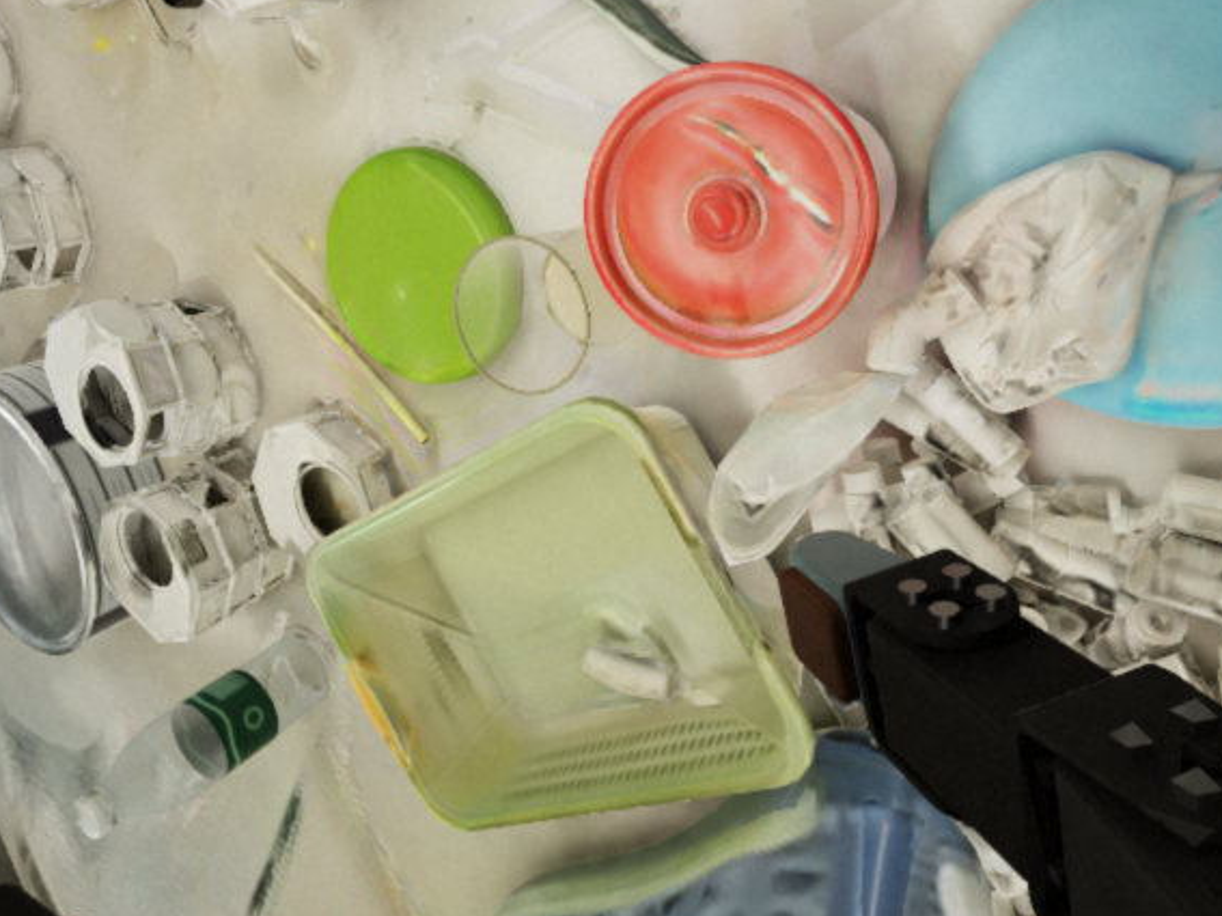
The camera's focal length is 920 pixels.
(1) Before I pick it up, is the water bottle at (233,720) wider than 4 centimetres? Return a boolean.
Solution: True
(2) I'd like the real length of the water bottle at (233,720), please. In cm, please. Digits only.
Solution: 18.6
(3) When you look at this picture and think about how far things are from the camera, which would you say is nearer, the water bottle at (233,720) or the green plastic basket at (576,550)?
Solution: green plastic basket
